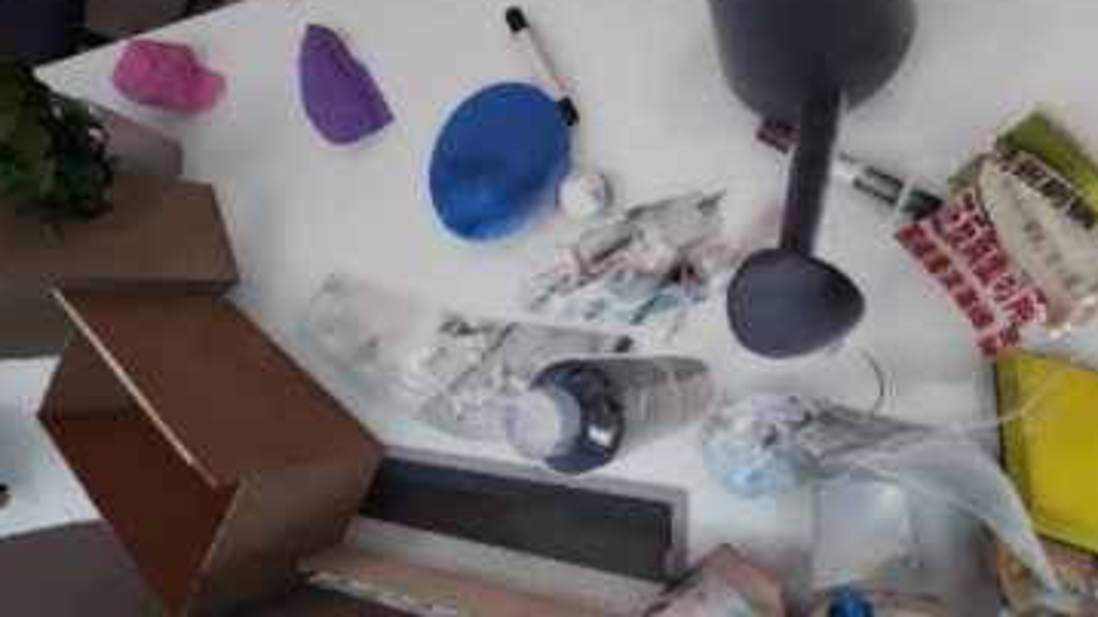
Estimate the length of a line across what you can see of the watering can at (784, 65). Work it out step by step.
Actual span ~ 12.6 cm
Edges: (720, 71), (904, 56)
Span in pixels = sqrt((904 - 720)**2 + (71 - 56)**2) = 185 px
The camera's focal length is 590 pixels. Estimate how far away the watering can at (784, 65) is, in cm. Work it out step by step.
Depth = focal length * actual span / span in pixels = 590 * 12.6 / 185 = 40.2 cm
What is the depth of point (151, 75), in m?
0.759
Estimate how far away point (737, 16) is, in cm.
36.1
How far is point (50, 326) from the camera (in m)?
0.634
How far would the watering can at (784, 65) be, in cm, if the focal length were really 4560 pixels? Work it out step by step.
Depth = focal length * actual span / span in pixels = 4560 * 12.6 / 185 = 310.6 cm
